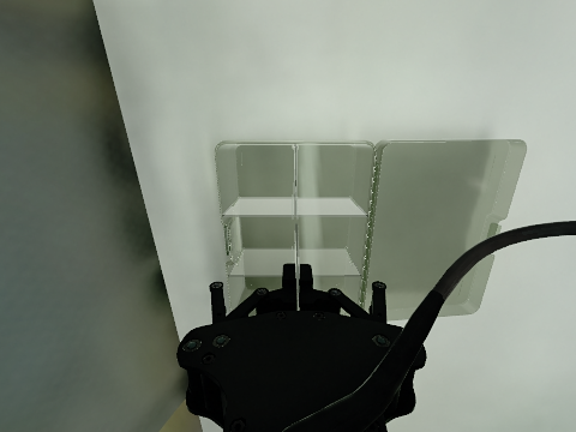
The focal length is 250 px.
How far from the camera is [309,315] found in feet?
0.35

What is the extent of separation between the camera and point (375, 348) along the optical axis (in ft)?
0.30

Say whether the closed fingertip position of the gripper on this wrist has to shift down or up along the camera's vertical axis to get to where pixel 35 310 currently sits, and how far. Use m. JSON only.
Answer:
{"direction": "down", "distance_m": 0.038}

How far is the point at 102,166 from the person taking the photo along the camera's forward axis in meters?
0.24

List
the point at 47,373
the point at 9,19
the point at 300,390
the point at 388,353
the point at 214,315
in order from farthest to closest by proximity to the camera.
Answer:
the point at 47,373 > the point at 9,19 > the point at 214,315 > the point at 300,390 > the point at 388,353

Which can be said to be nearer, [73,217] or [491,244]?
[491,244]

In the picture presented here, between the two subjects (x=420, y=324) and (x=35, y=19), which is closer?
(x=420, y=324)

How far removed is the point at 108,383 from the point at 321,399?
28.2 centimetres

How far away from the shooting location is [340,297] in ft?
0.41

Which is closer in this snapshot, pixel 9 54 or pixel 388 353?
pixel 388 353

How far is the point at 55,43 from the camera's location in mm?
192

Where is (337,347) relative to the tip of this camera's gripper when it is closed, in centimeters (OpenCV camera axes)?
(1.2, 1.1, -6.9)

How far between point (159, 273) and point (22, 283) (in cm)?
13.1

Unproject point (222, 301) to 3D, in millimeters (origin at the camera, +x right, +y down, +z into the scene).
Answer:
(-31, 41, 122)

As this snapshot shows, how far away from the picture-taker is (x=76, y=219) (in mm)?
228

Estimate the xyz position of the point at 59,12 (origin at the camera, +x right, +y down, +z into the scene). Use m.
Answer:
(-0.166, -0.149, 0.189)

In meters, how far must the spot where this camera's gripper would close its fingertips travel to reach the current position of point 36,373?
0.23

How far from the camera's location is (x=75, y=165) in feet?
0.73

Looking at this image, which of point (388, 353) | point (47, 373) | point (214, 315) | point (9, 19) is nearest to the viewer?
point (388, 353)

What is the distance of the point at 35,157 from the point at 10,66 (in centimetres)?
6.0

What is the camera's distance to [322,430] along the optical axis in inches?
1.35

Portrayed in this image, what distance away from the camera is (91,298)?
0.802ft

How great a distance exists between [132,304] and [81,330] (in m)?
0.05

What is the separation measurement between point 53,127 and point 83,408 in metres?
0.25

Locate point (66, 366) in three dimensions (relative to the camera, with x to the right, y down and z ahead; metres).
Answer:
(-0.192, 0.132, 0.225)

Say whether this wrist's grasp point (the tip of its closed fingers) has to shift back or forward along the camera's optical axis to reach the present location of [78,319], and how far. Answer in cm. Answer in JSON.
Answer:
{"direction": "forward", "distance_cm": 7.4}

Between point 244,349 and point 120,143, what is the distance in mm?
257
